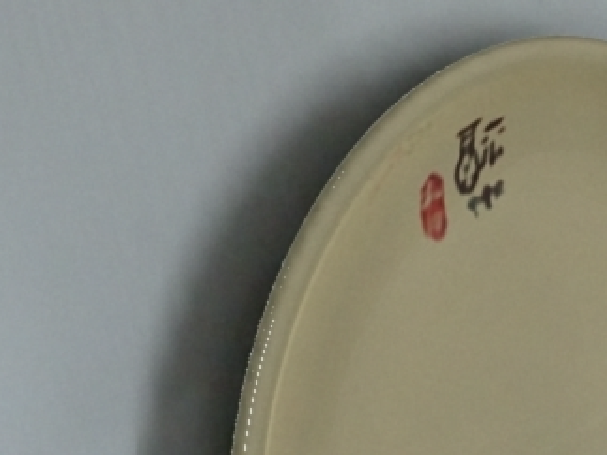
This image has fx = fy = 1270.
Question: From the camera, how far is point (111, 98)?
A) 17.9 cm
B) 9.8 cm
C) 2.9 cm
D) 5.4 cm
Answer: A)

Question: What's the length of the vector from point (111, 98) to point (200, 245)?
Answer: 2.5 cm

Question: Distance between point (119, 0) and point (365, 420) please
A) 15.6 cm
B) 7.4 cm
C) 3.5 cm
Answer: B)

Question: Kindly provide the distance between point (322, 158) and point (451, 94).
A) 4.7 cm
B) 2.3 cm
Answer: B)

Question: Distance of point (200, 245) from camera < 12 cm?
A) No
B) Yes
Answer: A)

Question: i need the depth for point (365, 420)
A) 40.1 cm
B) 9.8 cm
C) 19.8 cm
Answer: C)

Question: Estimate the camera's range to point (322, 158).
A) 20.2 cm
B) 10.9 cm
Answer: A)

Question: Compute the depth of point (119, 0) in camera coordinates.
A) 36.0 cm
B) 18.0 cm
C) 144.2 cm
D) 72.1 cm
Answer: B)

